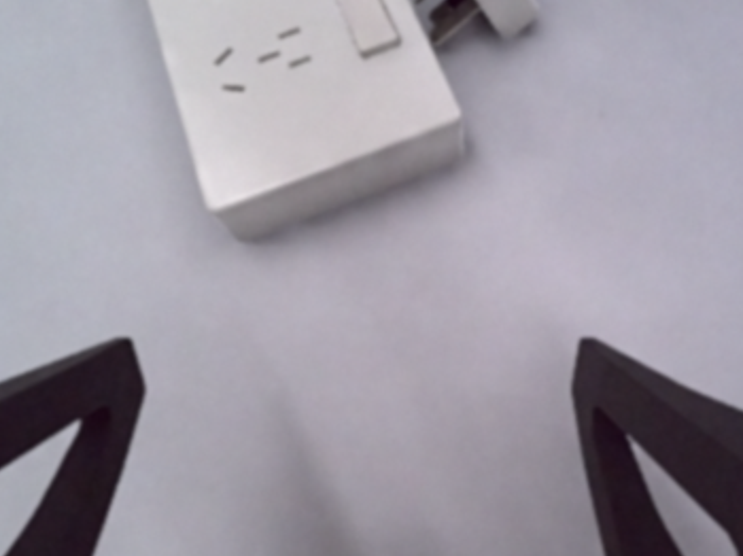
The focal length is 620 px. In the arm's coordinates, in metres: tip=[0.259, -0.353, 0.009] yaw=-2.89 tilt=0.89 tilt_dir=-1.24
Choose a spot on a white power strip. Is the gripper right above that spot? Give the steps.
White power strip: at (264, 107)
Spot straight below the gripper: (397, 410)
Offset right in the image: about -0.040 m
Offset up in the image: about 0.096 m
Image right, in the arm's axes = (cos(yaw), sin(yaw)) = (cos(-2.89), sin(-2.89)) = (-0.969, -0.249)
Image up, in the arm's axes = (-sin(yaw), cos(yaw)) = (0.249, -0.969)
Move = offset right * image right + offset up * image up = -0.040 * (-0.969, -0.249) + 0.096 * (0.249, -0.969) = (0.063, -0.083) m
New position = tip + move = (0.259, -0.353) + (0.063, -0.083) = (0.322, -0.436) m
Distance to move = sqrt(0.063^2 + (-0.083)^2) = 0.104 m
Lined up (within 0.02 m)? 0.104 >= 0.02, so no
